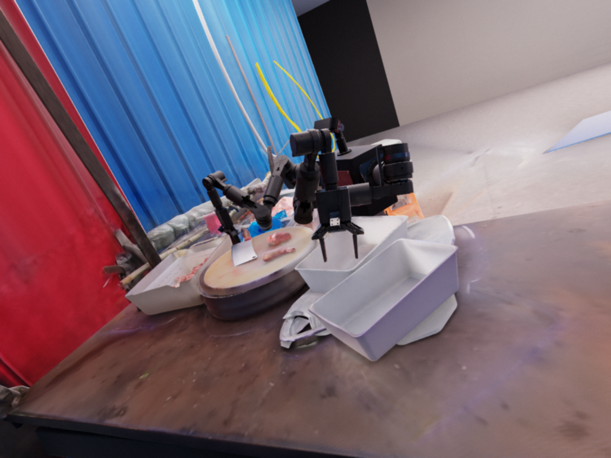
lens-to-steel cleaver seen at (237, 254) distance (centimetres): 134.0
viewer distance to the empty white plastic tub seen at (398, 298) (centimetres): 92.7
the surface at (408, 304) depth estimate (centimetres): 75.5
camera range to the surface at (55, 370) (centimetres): 126.8
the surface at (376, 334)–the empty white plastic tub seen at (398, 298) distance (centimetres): 23.0
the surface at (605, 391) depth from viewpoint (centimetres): 54.3
